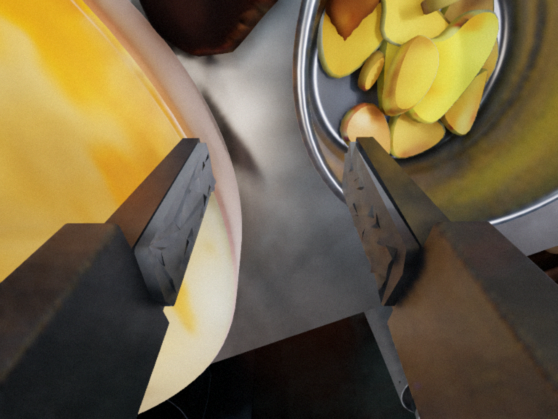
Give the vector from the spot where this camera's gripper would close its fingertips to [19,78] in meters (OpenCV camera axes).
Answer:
(-0.103, -0.040, 0.031)

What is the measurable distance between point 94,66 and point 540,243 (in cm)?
36.2

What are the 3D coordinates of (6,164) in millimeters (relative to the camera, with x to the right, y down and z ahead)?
(-125, -21, 119)

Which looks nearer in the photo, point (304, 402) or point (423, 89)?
point (423, 89)

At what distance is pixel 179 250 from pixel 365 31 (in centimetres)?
17.5

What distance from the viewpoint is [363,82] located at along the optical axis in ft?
0.55

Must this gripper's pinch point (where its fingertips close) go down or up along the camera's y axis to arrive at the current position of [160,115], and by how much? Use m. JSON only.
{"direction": "up", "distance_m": 0.028}

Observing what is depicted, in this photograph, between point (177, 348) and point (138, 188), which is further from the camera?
point (177, 348)

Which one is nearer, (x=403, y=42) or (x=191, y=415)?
(x=403, y=42)

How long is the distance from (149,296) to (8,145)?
131 mm

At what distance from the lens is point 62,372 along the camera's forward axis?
0.99 inches

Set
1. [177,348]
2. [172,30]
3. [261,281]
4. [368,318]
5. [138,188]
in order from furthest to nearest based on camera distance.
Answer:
[368,318] > [261,281] > [177,348] > [172,30] > [138,188]

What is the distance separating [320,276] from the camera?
0.839ft

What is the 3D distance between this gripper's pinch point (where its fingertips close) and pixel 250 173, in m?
0.14

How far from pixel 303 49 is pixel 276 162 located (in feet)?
0.36

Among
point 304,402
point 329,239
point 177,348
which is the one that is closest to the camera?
point 177,348

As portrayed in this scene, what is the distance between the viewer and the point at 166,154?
119 millimetres

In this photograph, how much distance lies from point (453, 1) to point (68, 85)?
0.18 m

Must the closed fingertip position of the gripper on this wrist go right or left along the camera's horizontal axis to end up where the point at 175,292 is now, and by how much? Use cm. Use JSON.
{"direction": "left", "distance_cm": 1.8}

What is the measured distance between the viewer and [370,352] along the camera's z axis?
0.95 metres

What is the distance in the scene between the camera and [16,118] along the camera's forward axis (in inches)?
4.34

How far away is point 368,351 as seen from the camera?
95.6 cm

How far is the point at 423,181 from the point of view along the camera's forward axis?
7.00 inches

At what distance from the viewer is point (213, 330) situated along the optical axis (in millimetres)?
174

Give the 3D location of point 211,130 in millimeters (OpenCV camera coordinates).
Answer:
(-42, -49, 160)

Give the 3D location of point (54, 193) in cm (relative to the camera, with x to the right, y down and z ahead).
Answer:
(-10.9, -0.8, 12.6)

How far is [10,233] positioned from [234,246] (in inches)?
4.57
